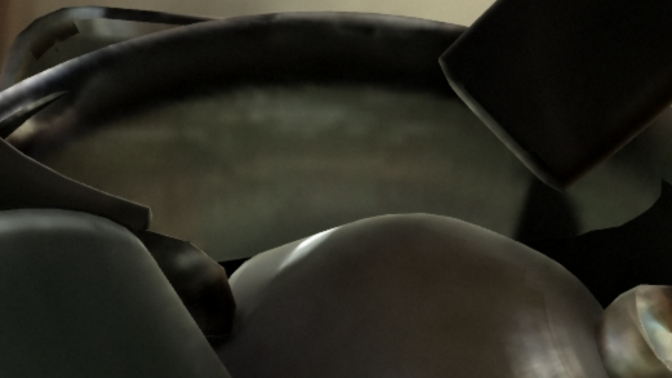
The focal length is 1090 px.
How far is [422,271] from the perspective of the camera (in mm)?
214

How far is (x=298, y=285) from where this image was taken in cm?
22.1

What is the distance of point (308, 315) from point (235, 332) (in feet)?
0.058

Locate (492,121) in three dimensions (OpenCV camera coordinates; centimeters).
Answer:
(2.9, -1.3, 20.3)

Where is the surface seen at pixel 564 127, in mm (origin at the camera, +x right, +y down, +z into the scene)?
(41, -11, 196)

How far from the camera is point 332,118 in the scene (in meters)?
0.252

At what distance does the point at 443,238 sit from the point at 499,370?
34 millimetres

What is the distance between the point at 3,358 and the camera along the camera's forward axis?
0.482 ft

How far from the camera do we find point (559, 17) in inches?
7.92

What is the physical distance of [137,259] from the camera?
0.594ft

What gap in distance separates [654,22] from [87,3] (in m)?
0.219

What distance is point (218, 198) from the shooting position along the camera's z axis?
26.9cm

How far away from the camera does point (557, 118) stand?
0.646 feet

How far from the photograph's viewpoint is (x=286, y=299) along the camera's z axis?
0.219 m

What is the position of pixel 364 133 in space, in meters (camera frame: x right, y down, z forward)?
(0.007, -0.013, 0.255)
